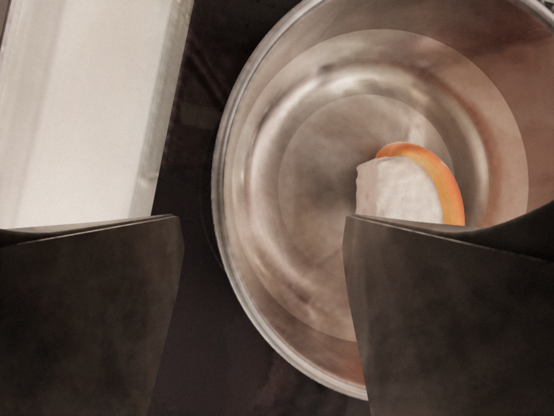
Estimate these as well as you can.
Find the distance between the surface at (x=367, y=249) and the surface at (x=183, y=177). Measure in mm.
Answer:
96 mm
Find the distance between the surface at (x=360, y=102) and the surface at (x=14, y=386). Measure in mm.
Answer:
155 mm
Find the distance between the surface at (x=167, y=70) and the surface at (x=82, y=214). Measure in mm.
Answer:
57 mm
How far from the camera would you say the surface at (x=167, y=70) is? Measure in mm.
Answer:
Depth: 173 mm.
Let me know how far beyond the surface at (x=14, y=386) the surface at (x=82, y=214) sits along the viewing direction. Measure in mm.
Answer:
Just about 123 mm.
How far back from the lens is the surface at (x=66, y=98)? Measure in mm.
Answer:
It's 171 mm away.
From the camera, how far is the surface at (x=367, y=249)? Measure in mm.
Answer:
93 mm, roughly.
